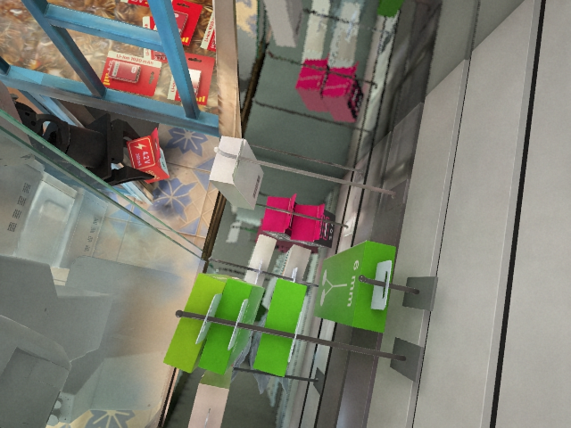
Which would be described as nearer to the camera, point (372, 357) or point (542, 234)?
point (542, 234)

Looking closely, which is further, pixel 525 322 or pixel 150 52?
pixel 150 52

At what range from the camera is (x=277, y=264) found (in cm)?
80.8

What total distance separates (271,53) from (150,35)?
0.22 m

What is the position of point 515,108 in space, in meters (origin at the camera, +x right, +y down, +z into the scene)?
(0.168, -0.077, 0.293)

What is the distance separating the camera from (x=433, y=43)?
38.9cm

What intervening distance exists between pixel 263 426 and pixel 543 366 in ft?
2.15

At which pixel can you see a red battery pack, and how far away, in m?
[120, 78], 0.810 m

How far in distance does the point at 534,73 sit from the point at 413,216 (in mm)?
177

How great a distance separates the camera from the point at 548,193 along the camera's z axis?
0.24 metres

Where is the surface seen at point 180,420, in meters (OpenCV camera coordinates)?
(-0.193, 0.381, 0.737)

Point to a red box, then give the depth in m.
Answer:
(145, 157), 0.665 m

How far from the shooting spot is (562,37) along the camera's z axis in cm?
26.0

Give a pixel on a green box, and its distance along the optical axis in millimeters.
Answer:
(235, 305), 358 millimeters

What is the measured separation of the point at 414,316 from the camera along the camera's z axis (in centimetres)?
36.5

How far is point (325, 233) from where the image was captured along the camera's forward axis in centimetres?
72.6

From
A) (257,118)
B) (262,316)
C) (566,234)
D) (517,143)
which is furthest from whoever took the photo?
(262,316)

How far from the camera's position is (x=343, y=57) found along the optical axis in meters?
0.45

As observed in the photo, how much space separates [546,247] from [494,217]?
5.8 centimetres

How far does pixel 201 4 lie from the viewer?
87.2 centimetres
